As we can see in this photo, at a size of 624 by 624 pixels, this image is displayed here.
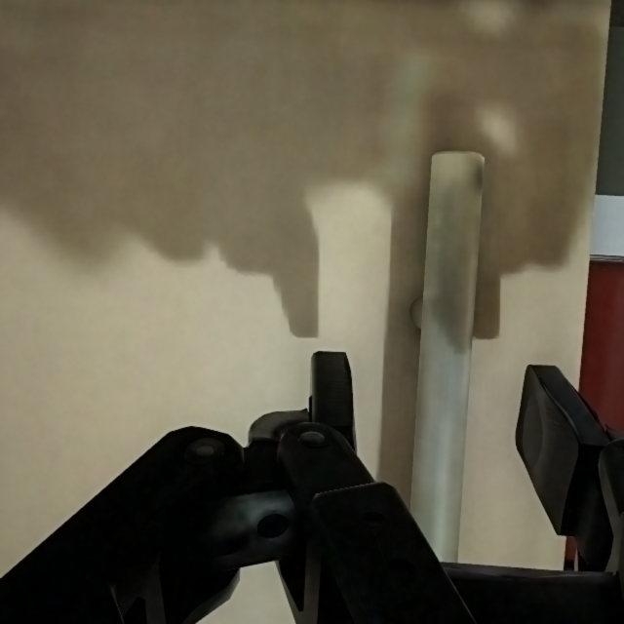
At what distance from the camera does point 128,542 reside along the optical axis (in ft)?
0.30

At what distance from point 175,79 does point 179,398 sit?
8.5 centimetres

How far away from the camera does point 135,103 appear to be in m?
0.19

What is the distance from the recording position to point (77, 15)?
184mm

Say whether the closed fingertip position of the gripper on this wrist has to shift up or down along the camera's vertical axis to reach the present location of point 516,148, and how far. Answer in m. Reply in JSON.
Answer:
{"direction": "up", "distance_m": 0.064}

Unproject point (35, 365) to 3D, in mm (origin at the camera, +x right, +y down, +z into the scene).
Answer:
(-75, 14, 190)

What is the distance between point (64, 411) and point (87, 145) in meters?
0.07

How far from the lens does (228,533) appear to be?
115 mm

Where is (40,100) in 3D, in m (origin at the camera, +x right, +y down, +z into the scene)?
(-0.072, -0.056, 0.185)

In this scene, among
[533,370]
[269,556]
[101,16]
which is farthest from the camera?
[101,16]

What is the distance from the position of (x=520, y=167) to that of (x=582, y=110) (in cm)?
2.3

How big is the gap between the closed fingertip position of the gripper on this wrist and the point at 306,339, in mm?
40

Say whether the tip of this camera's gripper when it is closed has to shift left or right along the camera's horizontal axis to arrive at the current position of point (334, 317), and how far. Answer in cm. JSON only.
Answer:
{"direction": "left", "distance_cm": 2.2}

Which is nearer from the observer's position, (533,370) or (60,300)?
(533,370)

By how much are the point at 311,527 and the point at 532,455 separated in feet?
0.25

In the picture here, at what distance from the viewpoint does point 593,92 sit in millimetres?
191

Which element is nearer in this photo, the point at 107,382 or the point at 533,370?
the point at 533,370

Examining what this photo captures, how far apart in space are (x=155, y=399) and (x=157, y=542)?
0.326 feet

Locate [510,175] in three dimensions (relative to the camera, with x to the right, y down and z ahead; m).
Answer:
(0.054, -0.037, 0.192)

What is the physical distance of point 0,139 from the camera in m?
0.19

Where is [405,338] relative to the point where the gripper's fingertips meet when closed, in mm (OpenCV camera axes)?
(-2, -12, 25)

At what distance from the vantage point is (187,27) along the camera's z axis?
0.608ft

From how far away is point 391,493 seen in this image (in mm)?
97

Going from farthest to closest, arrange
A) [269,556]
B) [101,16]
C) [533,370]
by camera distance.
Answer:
1. [101,16]
2. [533,370]
3. [269,556]

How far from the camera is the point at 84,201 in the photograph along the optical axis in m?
0.19

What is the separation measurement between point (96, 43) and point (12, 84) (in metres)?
0.03

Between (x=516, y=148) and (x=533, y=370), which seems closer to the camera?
(x=533, y=370)
